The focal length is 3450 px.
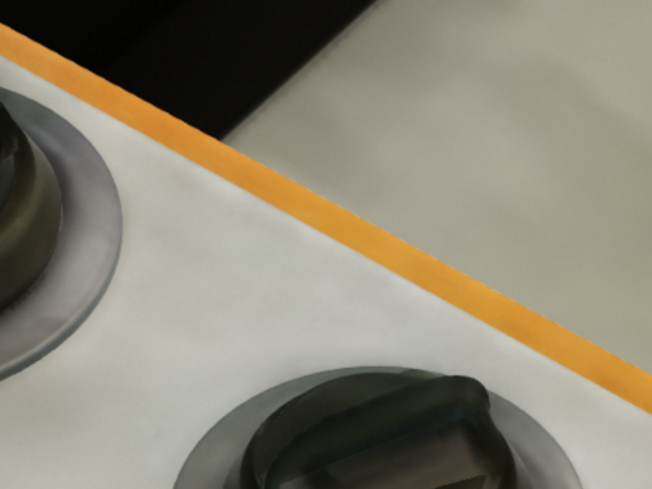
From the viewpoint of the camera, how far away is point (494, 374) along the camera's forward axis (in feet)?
1.40

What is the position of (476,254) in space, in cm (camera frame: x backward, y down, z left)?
(-126.6, 0.4, -5.5)

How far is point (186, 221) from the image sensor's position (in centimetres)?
44.7

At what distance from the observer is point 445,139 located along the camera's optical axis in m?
1.31

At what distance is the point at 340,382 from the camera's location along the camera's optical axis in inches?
16.10

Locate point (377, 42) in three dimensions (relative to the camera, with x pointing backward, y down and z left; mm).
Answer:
(-1349, -79, -20)

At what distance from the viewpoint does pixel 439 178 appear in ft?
4.25

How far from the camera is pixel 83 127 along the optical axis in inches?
18.12

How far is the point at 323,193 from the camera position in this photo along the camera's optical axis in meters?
1.29

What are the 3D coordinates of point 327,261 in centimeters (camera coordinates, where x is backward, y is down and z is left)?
(-44.2, 0.2, 0.0)

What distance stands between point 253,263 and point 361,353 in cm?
2.1

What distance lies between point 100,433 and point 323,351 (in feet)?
0.10

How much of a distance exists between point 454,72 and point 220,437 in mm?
924

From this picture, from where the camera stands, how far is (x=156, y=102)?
124.6 cm

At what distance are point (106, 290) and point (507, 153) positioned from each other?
2.859 feet

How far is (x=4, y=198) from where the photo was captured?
1.423 feet

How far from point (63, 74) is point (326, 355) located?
79 millimetres
